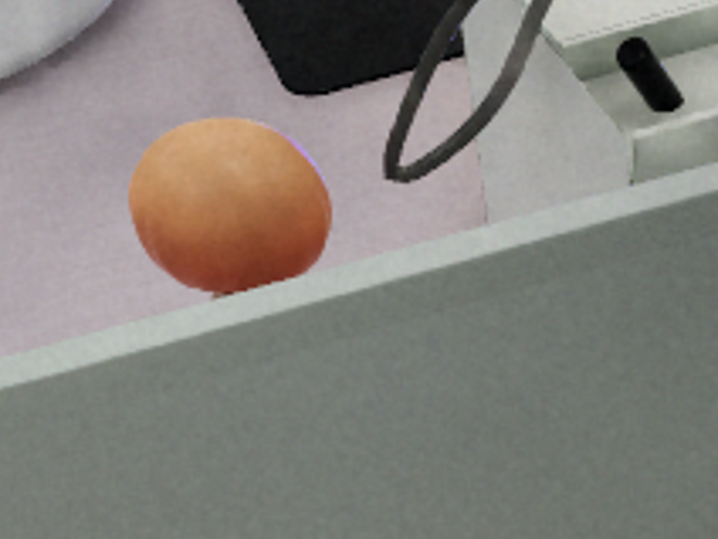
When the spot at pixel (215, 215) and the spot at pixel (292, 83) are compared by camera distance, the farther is the spot at pixel (292, 83).
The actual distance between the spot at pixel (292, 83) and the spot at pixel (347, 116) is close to 1.2 in.
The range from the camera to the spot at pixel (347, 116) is 21.6 in.
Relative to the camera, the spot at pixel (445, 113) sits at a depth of 21.3 in.
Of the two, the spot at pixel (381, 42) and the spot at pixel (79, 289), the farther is the spot at pixel (381, 42).
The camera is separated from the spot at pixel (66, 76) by 23.6 in.
